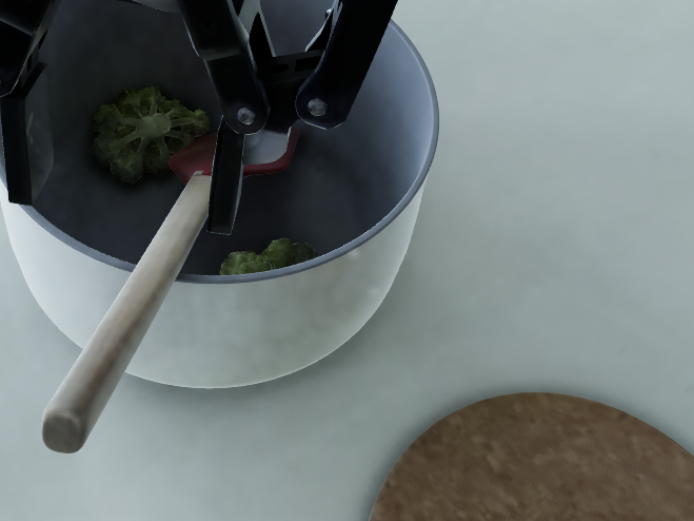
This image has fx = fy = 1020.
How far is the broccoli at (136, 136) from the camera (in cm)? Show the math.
Actual span ≈ 5.2 cm
Endpoints: (107, 166), (172, 100)
Span in the image = √((172 - 107)² + (166 - 100)²) = 93 px
Depth = focal length · actual span / span in the image = 1020 · 5.2 / 93 = 57.0 cm
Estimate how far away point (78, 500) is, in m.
0.449
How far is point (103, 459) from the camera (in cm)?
46.2
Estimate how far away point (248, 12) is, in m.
0.263
